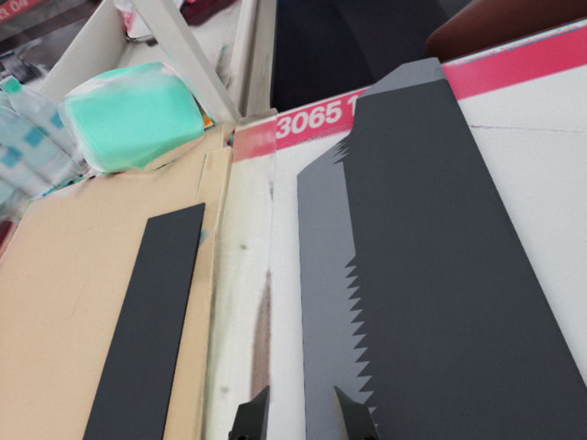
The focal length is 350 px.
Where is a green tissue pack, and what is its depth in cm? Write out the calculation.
Pixel: (140, 118)
Endpoints: (105, 72), (161, 165)
Size in the image = √((161 − 105)² + (165 − 72)²) = 109 px
True size ≈ 15.1 cm
Distance from the camera = focal length × true size / size in the image = 350 × 15.1 / 109 = 48.5 cm
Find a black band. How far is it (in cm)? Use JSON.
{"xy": [171, 262], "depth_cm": 36.9}
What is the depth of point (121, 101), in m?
0.43
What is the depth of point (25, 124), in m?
0.66
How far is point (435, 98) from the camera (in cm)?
37.4
